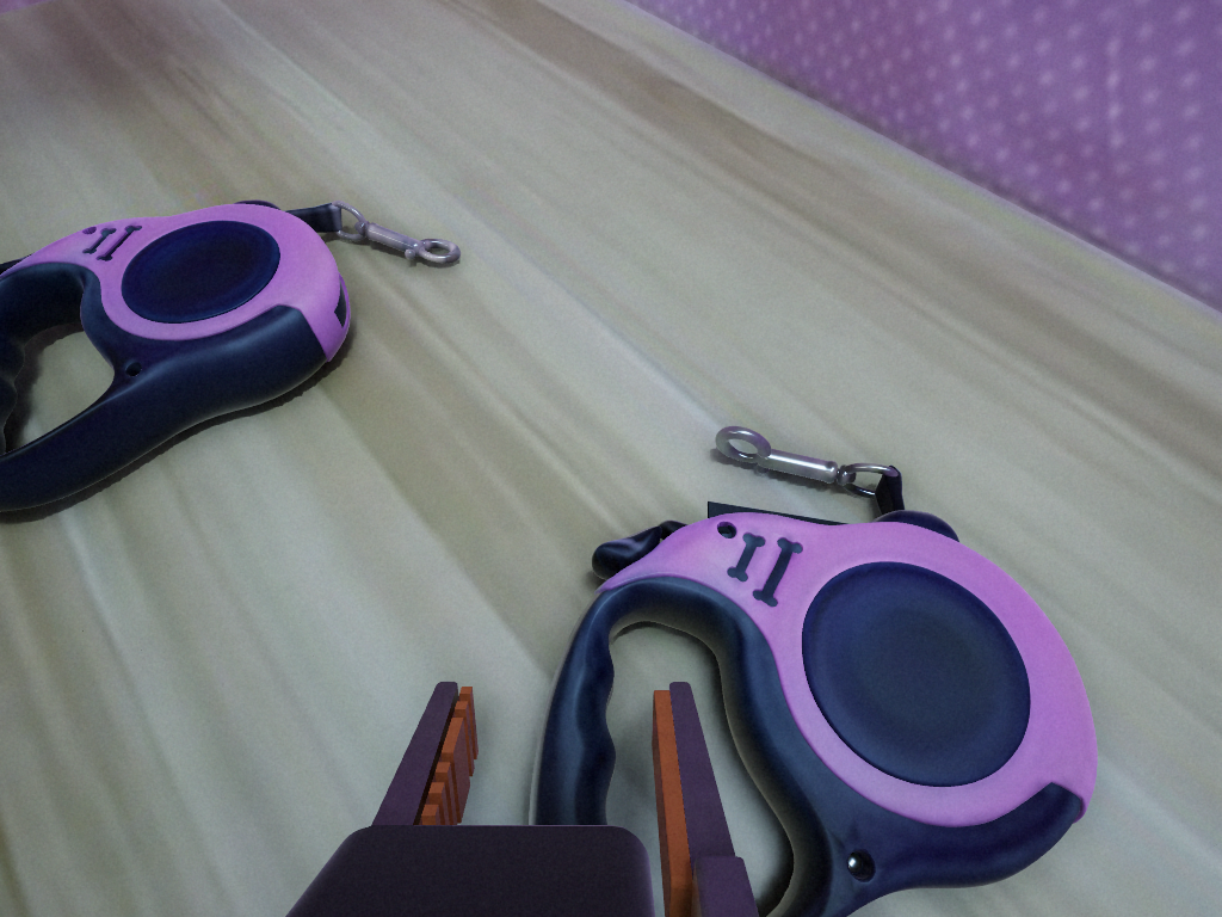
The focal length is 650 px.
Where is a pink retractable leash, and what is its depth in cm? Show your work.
Location: (940, 707)
Edges: (582, 611), (1096, 776)
Apparent size = √((1096 − 582)² + (776 − 611)²) = 540 px
Real size ≈ 11.1 cm
Distance = focal length × real size / apparent size = 650 × 11.1 / 540 = 13.4 cm
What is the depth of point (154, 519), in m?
0.194
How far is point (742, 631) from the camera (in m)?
0.147
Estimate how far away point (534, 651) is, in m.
0.173
